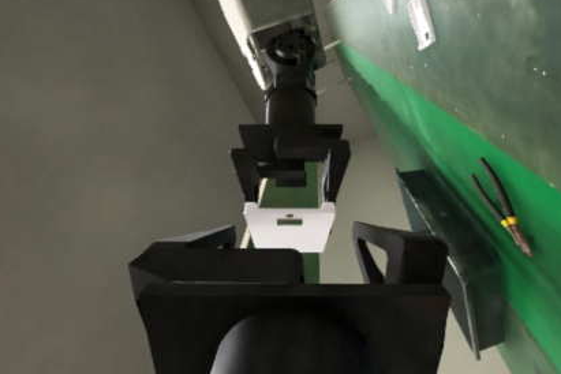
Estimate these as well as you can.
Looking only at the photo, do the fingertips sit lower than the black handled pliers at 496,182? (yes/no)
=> Yes
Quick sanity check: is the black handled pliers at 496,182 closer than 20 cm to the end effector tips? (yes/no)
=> No
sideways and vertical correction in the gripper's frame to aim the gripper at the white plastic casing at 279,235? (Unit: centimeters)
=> Left: 1.3 cm; down: 1.6 cm
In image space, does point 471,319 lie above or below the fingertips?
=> Below
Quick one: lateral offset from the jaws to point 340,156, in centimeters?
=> Right: 4.3 cm
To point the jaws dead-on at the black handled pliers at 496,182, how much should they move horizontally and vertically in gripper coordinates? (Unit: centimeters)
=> Right: 31.3 cm; down: 2.3 cm
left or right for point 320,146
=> Right
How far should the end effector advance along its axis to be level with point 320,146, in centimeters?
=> About 6.1 cm
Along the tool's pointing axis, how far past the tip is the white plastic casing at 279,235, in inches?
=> About 0.8 in
